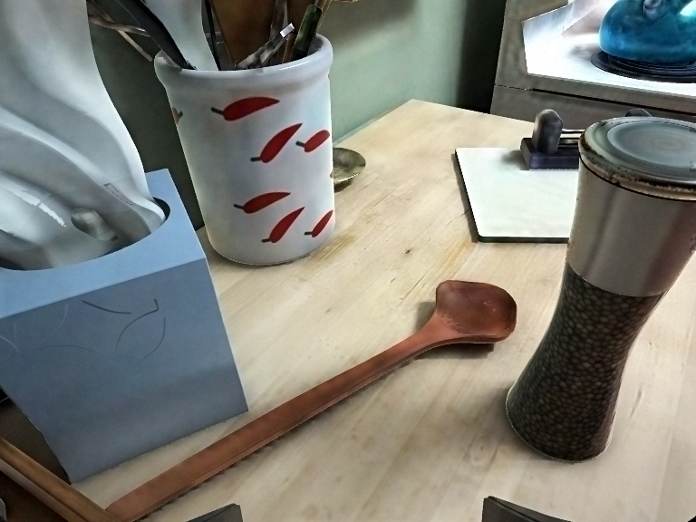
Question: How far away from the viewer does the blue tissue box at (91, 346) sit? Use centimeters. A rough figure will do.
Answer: 24 centimeters.

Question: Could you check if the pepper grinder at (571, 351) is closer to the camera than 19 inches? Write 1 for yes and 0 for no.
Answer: 1

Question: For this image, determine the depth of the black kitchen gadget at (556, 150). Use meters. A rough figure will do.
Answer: 0.55 meters.

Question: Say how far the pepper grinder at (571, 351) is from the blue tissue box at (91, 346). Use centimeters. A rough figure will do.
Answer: 25 centimeters.

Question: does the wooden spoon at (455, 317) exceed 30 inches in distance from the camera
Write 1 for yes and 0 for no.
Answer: 0

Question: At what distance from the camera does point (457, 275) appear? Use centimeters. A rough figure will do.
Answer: 42 centimeters.

